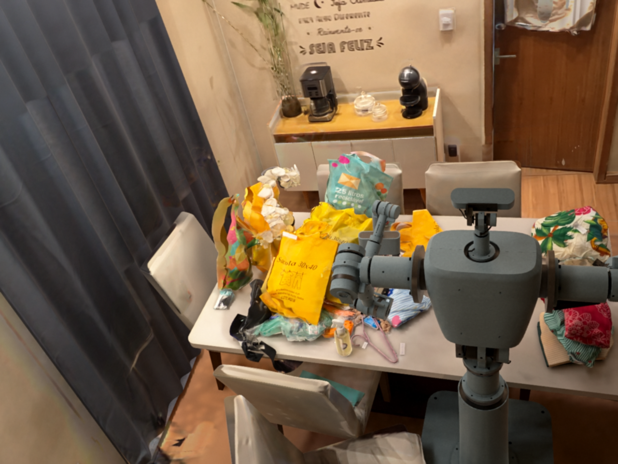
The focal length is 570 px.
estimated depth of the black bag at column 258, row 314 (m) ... 2.35
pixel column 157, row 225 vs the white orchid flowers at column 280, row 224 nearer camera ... white orchid flowers at column 280, row 224
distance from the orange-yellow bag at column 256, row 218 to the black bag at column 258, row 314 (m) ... 0.41
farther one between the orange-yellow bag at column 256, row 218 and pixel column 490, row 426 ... orange-yellow bag at column 256, row 218
